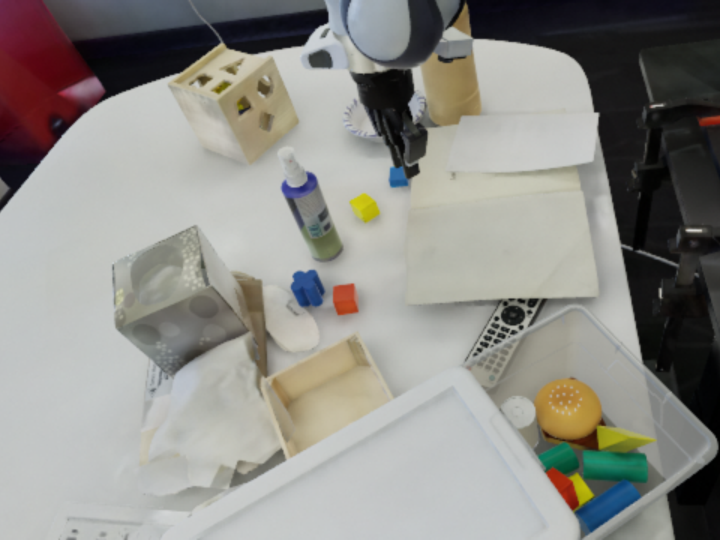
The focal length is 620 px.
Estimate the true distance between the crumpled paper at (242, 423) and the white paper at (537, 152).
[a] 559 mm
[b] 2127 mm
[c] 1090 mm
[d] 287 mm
[a] 559 mm
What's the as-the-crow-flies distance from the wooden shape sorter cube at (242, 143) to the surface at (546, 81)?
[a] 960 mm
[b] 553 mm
[b] 553 mm
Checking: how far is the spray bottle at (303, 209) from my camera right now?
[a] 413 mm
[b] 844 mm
[b] 844 mm
